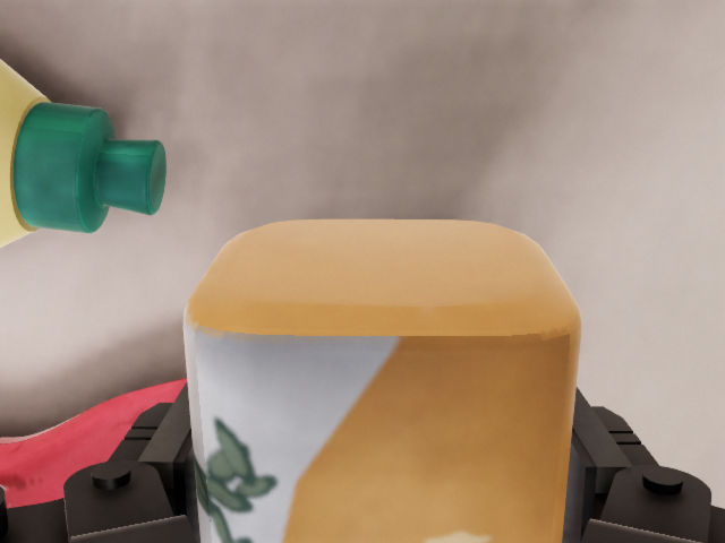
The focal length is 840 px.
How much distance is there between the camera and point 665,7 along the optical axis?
199 millimetres

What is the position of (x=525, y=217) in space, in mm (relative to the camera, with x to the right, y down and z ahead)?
(42, -14, 216)

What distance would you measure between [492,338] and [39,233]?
6.03 inches

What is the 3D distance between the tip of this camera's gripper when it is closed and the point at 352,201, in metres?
0.079

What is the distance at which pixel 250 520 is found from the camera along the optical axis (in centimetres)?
11.5

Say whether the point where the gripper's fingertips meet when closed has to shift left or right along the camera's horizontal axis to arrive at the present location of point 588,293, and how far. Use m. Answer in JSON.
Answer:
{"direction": "right", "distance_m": 0.057}

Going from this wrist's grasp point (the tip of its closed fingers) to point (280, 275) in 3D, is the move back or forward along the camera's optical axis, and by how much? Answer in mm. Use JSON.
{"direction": "back", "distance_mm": 30}

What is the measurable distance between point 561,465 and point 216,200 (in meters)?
0.127

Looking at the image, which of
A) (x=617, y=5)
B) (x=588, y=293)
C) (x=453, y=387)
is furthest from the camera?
(x=588, y=293)

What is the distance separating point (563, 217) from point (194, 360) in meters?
0.130

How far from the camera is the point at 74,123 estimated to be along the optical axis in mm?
174

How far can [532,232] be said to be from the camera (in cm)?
21.7

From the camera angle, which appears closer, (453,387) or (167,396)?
(453,387)

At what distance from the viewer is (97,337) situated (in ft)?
0.749

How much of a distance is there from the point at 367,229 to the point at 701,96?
10.7 centimetres

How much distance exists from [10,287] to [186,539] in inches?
6.26

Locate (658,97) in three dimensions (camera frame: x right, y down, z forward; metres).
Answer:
(0.073, -0.043, 0.206)

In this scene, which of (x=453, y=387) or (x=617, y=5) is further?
(x=617, y=5)

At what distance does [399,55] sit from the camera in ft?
0.669

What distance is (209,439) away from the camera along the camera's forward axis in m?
0.114

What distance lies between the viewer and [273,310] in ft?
0.360

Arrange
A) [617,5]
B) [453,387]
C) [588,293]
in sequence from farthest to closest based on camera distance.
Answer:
[588,293], [617,5], [453,387]

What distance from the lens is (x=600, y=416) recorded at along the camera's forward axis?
0.467ft

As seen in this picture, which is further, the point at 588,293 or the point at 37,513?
the point at 588,293

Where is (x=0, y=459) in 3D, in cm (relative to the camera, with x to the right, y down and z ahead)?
(-9.2, 4.8, 21.2)

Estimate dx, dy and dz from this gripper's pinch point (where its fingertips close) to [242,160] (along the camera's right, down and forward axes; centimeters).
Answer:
(-3.4, -5.8, 6.0)

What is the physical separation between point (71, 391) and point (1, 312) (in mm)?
29
